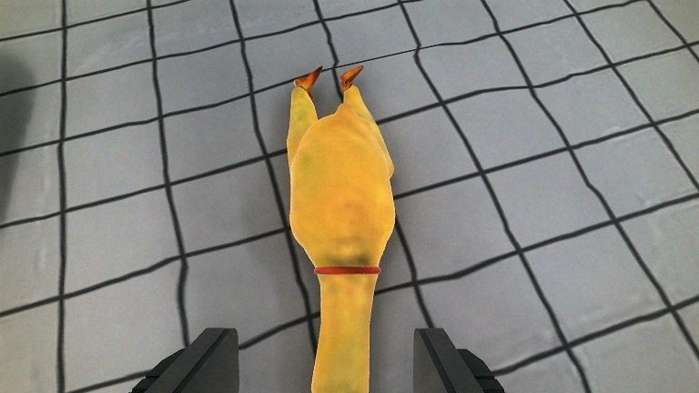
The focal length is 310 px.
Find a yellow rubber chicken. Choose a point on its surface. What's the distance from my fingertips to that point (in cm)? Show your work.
Where the fingertips would meet: pixel (324, 371), depth ≈ 7.9 cm
Yellow rubber chicken: pixel (351, 236), depth ≈ 11.0 cm
Ahead = object depth - fingertip depth = 11.0 - 7.9 = 3.1 cm
Right of the fingertips ≈ 0.7 cm
Down from the fingertips ≈ -3.0 cm
Total distance = √(ahead² + right² + down²) = √(3.1² + 0.7² + (-3.0)²) = 4.4 cm
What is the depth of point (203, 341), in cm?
7.2
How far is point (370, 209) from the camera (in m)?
0.111
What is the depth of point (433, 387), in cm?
6.4
